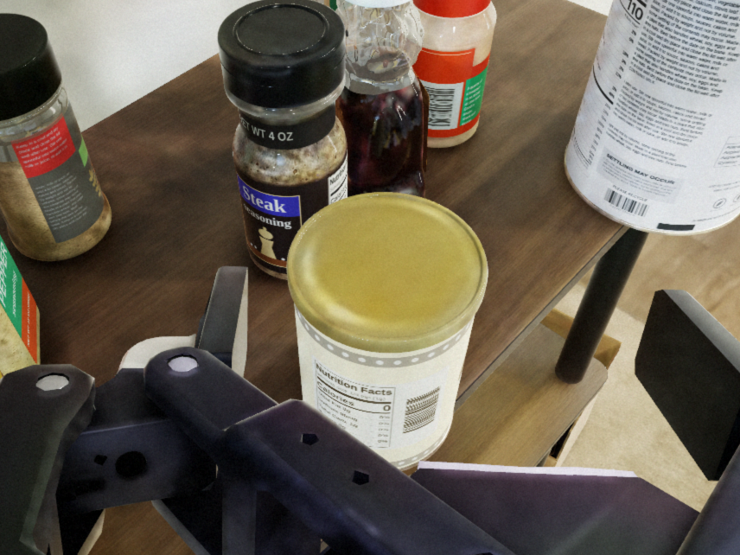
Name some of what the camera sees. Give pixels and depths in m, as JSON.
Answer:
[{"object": "white container", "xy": [685, 70], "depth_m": 0.339}, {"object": "black lidded spice bottle", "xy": [51, 217], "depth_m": 0.364}]

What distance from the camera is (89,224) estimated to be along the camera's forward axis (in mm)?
384

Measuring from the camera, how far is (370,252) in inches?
10.37

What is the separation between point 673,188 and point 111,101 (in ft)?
1.431

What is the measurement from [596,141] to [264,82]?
0.643 ft

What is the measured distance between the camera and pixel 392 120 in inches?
13.94

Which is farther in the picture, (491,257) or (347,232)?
(491,257)

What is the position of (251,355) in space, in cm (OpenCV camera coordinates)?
(-5.8, 3.8, 35.3)

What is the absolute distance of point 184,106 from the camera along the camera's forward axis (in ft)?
1.562

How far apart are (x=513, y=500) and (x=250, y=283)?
0.979 feet

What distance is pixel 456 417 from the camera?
729 millimetres

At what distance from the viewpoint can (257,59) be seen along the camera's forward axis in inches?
11.20

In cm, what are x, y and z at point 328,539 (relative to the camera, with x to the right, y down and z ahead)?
(-0.5, 2.9, 8.2)

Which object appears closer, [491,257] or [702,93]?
[702,93]

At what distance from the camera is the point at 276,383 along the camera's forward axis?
13.50 inches

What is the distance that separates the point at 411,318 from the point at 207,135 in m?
0.263

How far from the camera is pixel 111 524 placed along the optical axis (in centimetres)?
29.7

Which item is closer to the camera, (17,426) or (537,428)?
(17,426)
